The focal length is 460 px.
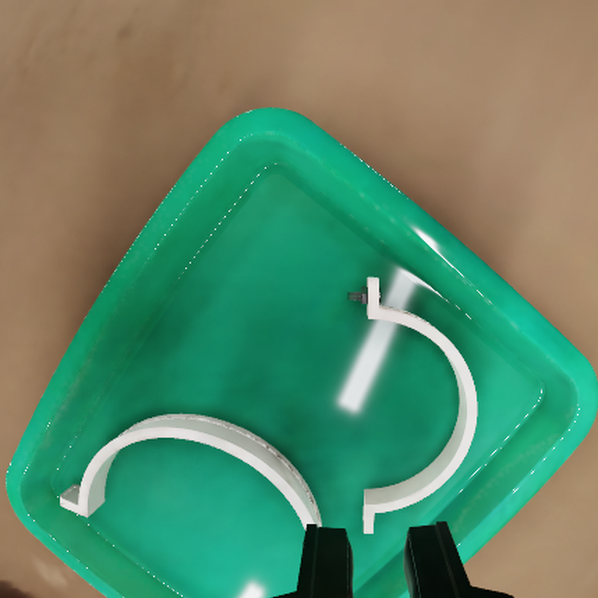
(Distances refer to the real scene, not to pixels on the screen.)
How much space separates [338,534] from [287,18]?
0.279 meters

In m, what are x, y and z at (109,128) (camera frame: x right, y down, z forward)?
(-0.126, -0.110, 0.269)

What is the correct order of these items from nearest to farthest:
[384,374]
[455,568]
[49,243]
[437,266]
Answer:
1. [455,568]
2. [437,266]
3. [384,374]
4. [49,243]

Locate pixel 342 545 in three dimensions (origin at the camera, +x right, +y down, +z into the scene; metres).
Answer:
(0.013, 0.087, 0.145)

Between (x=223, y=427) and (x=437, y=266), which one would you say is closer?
(x=437, y=266)

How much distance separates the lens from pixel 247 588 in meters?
0.279

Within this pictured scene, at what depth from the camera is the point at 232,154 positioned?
0.229m

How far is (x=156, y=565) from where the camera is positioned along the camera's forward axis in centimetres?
28.7

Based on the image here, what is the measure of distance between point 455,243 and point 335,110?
0.105m

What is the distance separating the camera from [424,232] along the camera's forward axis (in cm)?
21.9

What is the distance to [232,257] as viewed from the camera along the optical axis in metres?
0.261

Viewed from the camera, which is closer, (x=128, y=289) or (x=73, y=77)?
(x=128, y=289)

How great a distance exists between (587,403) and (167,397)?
24.8cm

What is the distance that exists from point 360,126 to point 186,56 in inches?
4.80

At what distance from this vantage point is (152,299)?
261 millimetres

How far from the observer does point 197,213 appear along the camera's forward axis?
242mm

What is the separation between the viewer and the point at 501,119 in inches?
9.40
